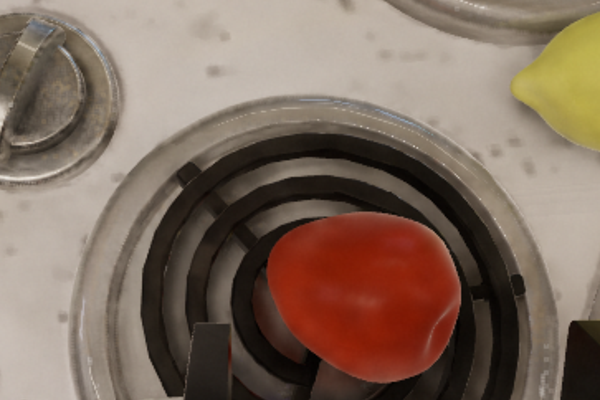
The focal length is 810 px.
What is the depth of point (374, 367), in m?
0.181
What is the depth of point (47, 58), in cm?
22.4
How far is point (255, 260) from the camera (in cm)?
21.3
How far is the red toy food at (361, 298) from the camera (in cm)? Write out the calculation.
Actual size: about 4.0 cm
Edges: (286, 324), (455, 267)
Size in pixels = sqrt((455 - 286)^2 + (324 - 267)^2) = 178 px
Depth = focal length * actual size / size in pixels = 810 * 4.0 / 178 = 18.2 cm
